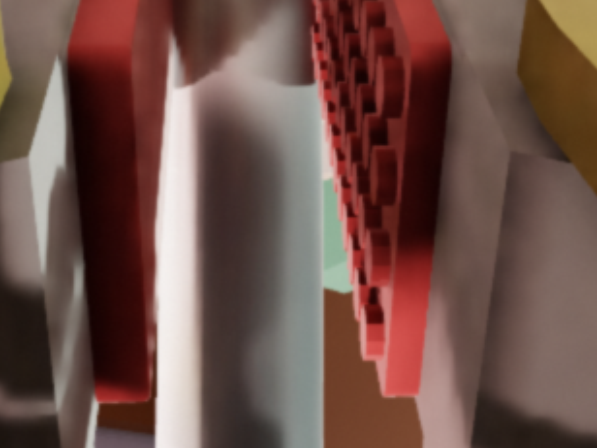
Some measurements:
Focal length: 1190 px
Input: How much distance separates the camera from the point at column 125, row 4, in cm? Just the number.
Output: 6.1
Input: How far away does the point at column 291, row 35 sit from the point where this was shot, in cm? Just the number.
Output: 10.3
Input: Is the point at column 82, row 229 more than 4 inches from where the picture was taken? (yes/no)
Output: No
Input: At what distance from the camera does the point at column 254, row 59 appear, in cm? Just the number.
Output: 10.1
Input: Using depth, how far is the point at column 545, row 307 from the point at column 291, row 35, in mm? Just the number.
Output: 59
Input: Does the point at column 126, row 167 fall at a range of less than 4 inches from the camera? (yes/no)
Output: Yes
